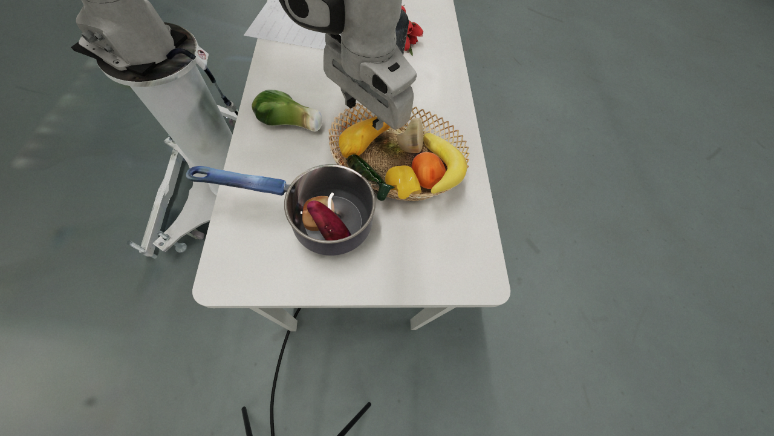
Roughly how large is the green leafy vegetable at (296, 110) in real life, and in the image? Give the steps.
Real size ≈ 16.6 cm
Opposite edges: (251, 105), (321, 113)
Apparent size = √((321 - 251)² + (113 - 105)²) = 70 px
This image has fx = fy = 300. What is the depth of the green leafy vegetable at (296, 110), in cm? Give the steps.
Distance = focal length · real size / apparent size = 300 · 16.6 / 70 = 71.1 cm
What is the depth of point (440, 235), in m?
0.638
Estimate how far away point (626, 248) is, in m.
1.546
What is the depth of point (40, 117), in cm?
153.1
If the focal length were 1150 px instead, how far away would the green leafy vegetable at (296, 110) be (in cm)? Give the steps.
Distance = focal length · real size / apparent size = 1150 · 16.6 / 70 = 272.7 cm
